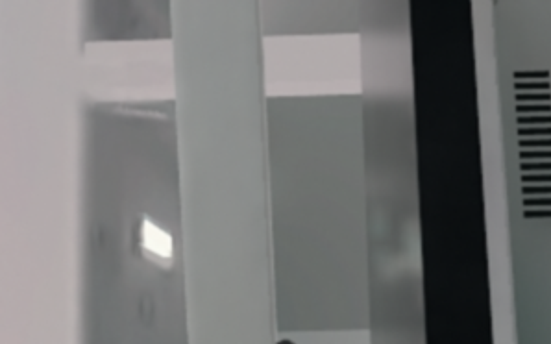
farther from camera (point [452, 143] vs point [505, 86]): point [505, 86]
point [503, 41] depth estimate (cm): 57.3
camera-to-point [433, 104] distance (cm): 34.2
point [420, 93] distance to camera (cm): 34.3
